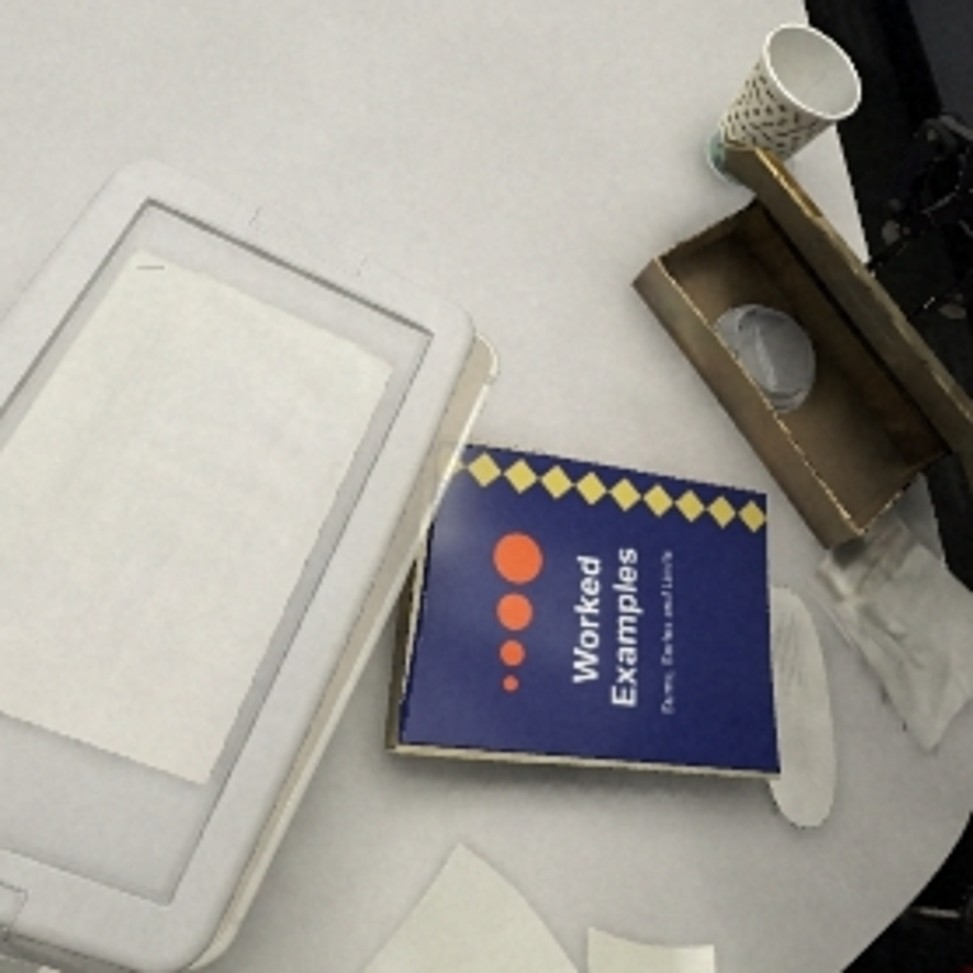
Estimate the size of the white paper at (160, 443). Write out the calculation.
Physical size ≈ 21.5 cm
Edges: (34, 723), (231, 287)
Size in the image = √((231 − 34)² + (723 − 287)²) = 478 px
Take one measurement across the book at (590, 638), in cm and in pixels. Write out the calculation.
Physical size ≈ 18.5 cm
Edges: (580, 765), (604, 462)
Size in the image = √((604 − 580)² + (765 − 462)²) = 304 px
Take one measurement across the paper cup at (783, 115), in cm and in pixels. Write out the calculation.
Physical size ≈ 7.3 cm
Edges: (746, 77), (811, 143)
Size in the image = √((811 − 746)² + (143 − 77)²) = 93 px
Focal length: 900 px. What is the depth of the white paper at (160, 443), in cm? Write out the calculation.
Distance = focal length × physical size / size in the image = 900 × 21.5 / 478 = 40.5 cm
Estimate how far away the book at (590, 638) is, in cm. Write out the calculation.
Distance = focal length × physical size / size in the image = 900 × 18.5 / 304 = 54.8 cm
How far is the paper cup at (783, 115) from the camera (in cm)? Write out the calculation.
Distance = focal length × physical size / size in the image = 900 × 7.3 / 93 = 70.6 cm
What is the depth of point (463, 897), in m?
0.503
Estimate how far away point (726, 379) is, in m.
0.673
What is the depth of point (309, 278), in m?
0.470
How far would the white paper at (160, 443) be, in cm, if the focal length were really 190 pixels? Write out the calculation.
Distance = focal length × physical size / size in the image = 190 × 21.5 / 478 = 8.5 cm
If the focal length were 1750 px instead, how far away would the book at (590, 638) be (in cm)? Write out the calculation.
Distance = focal length × physical size / size in the image = 1750 × 18.5 / 304 = 106.5 cm
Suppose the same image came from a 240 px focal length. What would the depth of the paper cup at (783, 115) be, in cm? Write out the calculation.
Distance = focal length × physical size / size in the image = 240 × 7.3 / 93 = 18.8 cm
